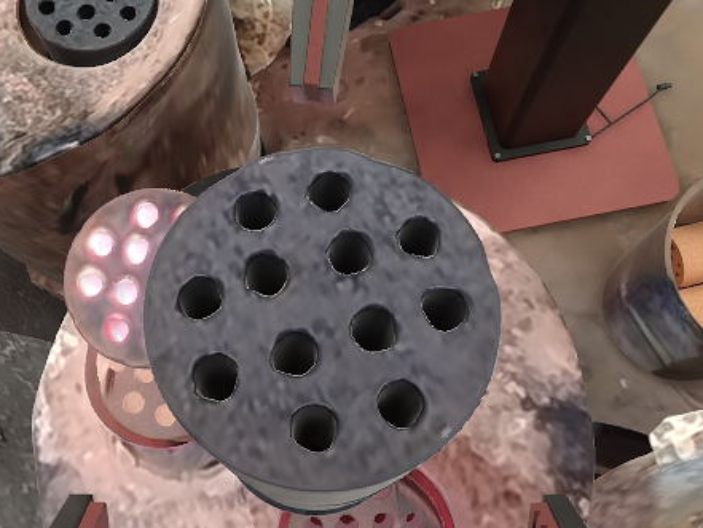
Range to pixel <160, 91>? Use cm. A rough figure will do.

52 cm.

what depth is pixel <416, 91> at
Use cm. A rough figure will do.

143 cm.

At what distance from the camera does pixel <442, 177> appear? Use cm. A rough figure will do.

138 cm.

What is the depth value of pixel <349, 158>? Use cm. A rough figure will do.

21 cm.

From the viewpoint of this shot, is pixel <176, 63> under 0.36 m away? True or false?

False.

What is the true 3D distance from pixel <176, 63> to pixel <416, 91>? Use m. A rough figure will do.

0.97 m.

